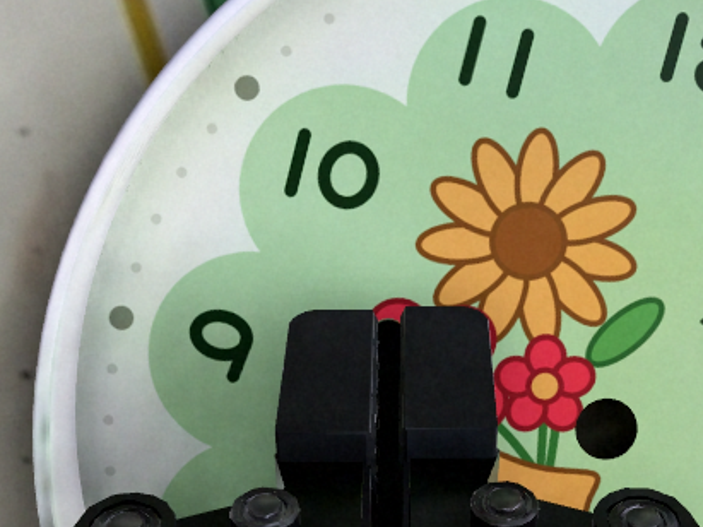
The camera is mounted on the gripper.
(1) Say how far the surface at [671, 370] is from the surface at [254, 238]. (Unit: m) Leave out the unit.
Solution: 0.048
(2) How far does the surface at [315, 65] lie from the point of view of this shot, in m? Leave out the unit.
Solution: 0.141
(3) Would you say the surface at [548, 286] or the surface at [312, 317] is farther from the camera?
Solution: surface at [548, 286]
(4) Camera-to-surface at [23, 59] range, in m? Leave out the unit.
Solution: 0.153
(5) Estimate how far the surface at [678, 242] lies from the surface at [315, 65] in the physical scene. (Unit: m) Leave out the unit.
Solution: 0.044
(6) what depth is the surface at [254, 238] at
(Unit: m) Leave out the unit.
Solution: 0.143
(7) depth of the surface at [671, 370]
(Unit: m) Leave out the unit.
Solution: 0.144
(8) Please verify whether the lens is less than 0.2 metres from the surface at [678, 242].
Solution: yep
